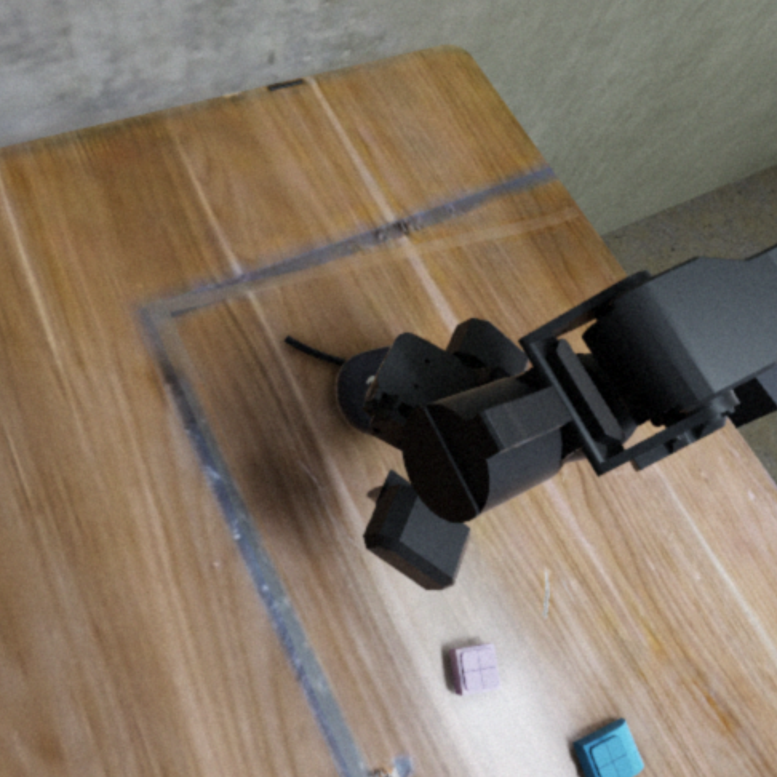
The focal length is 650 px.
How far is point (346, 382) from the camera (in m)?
0.57
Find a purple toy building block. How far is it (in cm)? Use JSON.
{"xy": [470, 661], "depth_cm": 49.8}
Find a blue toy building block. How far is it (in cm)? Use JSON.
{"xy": [597, 758], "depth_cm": 48.6}
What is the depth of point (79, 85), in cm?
62.6
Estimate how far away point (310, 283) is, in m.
0.64
